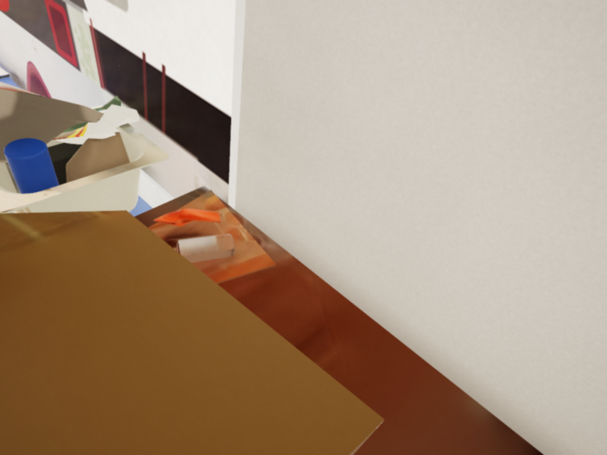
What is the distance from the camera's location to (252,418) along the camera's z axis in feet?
0.691

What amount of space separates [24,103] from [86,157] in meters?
0.091

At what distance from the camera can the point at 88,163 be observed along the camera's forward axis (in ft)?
1.740

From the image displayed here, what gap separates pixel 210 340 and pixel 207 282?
2.40 inches

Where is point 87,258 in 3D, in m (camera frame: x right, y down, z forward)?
(-0.144, 0.021, 0.270)

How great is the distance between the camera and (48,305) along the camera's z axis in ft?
0.729

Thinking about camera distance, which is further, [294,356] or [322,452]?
[294,356]

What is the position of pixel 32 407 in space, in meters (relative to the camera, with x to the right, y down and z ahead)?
(-0.114, 0.076, 0.171)

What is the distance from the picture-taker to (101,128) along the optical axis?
0.512 meters

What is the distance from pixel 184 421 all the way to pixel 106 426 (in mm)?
34

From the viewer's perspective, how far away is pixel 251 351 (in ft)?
0.837

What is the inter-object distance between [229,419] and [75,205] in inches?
17.10

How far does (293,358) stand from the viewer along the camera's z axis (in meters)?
0.265

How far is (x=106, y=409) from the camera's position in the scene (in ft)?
0.600

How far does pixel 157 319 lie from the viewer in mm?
246

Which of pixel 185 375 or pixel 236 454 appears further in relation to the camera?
pixel 185 375

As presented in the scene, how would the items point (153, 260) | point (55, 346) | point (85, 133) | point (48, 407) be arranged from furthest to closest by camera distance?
point (85, 133) → point (153, 260) → point (55, 346) → point (48, 407)

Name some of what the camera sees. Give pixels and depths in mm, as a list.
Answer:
- blue cylinder [27,178]: 483 mm
- whitish cylinder [217,243]: 428 mm
- orange strip [187,214]: 466 mm
